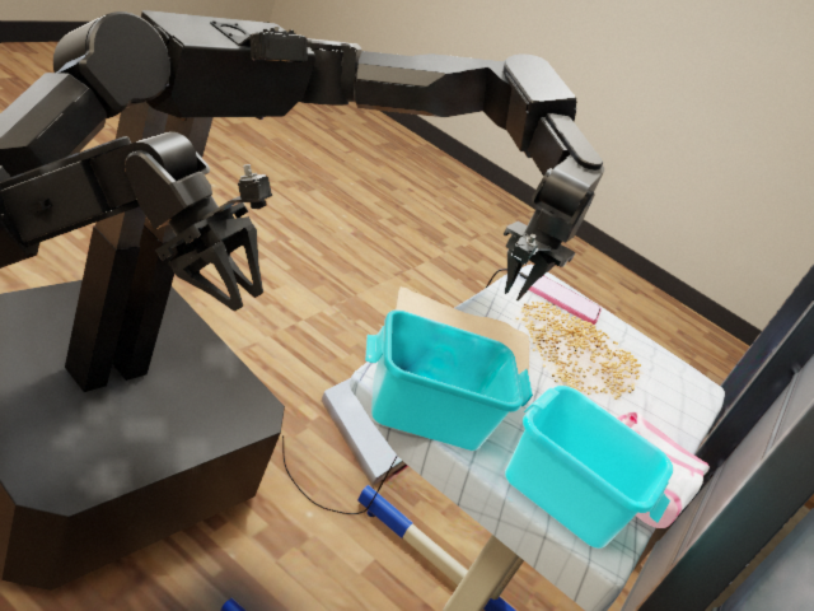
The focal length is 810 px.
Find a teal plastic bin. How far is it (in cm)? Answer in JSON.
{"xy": [427, 387], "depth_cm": 101.2}
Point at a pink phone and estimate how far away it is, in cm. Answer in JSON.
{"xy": [590, 309], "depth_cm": 156.2}
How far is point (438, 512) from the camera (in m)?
2.08
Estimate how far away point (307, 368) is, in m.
2.35
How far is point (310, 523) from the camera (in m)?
1.89
